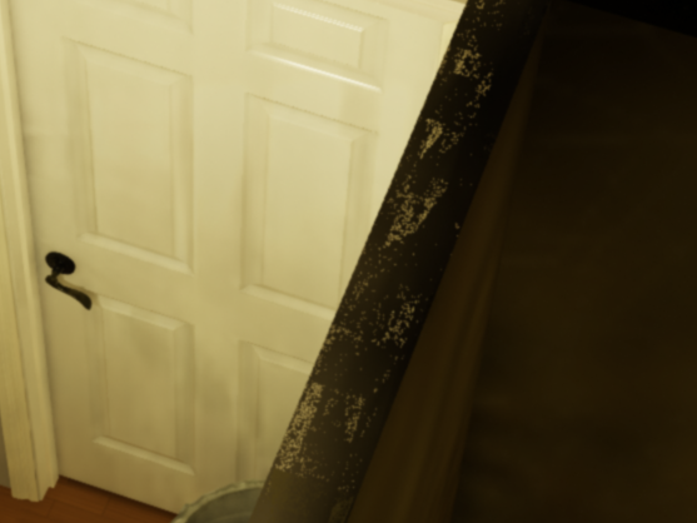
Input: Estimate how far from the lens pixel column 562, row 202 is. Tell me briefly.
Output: Close to 327 centimeters.
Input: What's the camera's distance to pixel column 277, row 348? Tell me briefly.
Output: 448 centimeters or so.
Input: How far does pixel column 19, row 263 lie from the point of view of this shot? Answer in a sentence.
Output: Pixel column 19, row 263 sits about 445 centimeters away.
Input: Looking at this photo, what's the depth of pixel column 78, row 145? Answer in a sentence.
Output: I'd say 417 centimeters.
